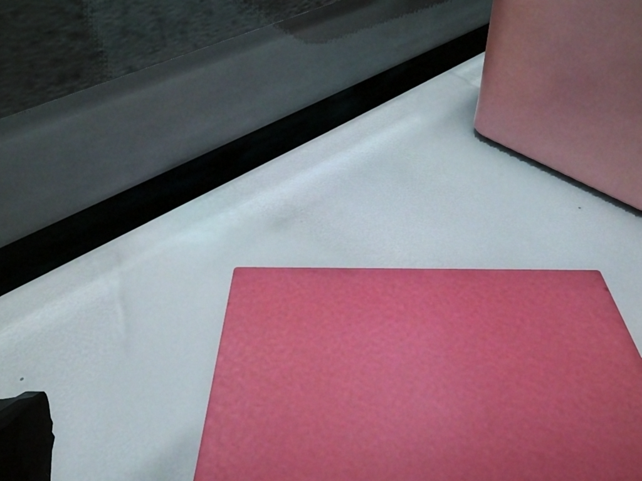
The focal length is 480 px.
[INFO] distance camera to the surface at x=26, y=53: 11.3cm
[INFO] dist the surface at x=270, y=341 to the surface at x=146, y=93: 11.9cm
[INFO] the surface at x=292, y=438 distance to camera: 6.0cm
[INFO] the surface at x=320, y=347 z-depth: 6.9cm
[INFO] depth separation the surface at x=270, y=341 to the surface at x=146, y=93: 8.8cm
[INFO] camera-to-surface at x=347, y=269 distance: 7.9cm
[INFO] real distance the surface at x=426, y=282 to the surface at x=347, y=269: 1.3cm
